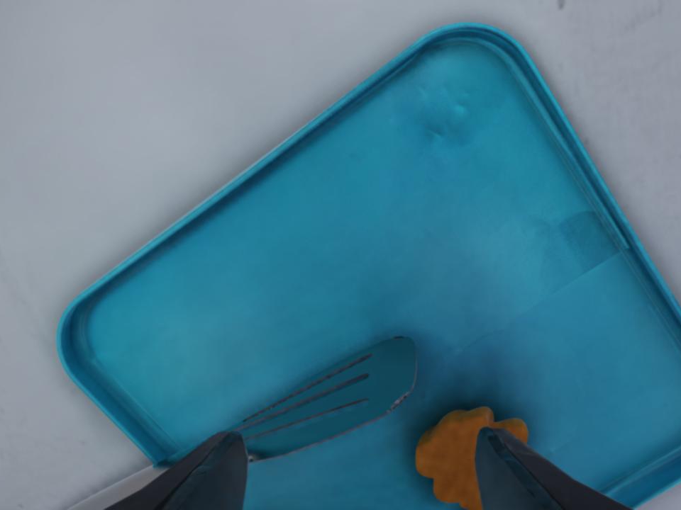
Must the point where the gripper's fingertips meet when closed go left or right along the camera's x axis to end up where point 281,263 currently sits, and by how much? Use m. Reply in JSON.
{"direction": "left", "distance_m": 0.024}

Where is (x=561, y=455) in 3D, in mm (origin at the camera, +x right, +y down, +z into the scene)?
(85, 77, 247)

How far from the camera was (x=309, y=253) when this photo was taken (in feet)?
0.732

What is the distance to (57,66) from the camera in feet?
0.688

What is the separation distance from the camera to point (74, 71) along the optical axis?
0.210 meters

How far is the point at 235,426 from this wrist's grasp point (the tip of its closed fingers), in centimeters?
9.0

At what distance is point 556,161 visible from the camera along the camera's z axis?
21.1 cm

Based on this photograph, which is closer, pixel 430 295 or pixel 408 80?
pixel 408 80

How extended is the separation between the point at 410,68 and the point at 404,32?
0.038ft

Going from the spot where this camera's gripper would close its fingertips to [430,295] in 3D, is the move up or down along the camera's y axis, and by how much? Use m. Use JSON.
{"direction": "up", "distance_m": 0.023}

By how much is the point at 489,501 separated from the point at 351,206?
0.110 metres

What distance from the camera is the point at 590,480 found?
25.0 centimetres

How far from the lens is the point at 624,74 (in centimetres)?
20.5

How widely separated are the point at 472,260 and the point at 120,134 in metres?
0.125

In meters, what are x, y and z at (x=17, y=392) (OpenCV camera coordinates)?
(-0.120, 0.051, 0.248)

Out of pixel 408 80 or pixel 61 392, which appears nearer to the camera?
pixel 408 80

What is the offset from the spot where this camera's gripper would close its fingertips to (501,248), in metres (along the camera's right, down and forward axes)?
(0.051, -0.040, 0.077)

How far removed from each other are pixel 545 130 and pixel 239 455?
13.8 centimetres

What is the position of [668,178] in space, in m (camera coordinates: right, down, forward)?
(0.111, -0.026, 0.216)

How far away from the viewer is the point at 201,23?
204 mm

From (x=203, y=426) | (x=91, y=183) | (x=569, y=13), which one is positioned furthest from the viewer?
(x=203, y=426)

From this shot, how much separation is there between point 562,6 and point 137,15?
13.2 centimetres

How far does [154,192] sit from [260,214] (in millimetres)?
37

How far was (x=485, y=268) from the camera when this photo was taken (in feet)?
0.732

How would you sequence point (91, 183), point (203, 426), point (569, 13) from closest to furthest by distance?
point (569, 13), point (91, 183), point (203, 426)

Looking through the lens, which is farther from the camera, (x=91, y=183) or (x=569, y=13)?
(x=91, y=183)

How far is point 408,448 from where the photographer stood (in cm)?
24.7
